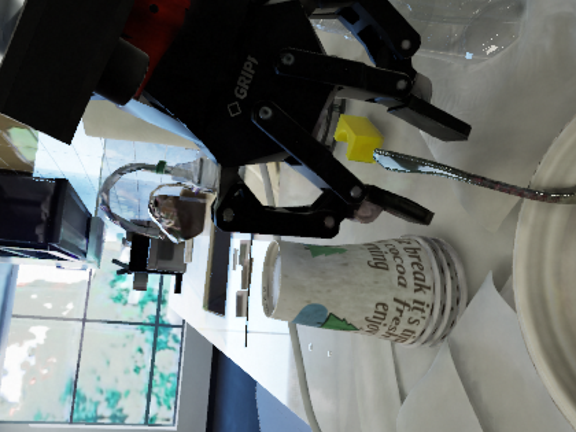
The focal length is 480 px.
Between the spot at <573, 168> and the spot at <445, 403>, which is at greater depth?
The spot at <445, 403>

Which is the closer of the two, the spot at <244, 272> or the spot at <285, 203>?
The spot at <285, 203>

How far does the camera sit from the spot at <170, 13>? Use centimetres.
17.9 centimeters

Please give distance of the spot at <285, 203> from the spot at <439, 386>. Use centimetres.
54.0 centimeters

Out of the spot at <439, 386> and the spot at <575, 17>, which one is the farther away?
The spot at <439, 386>

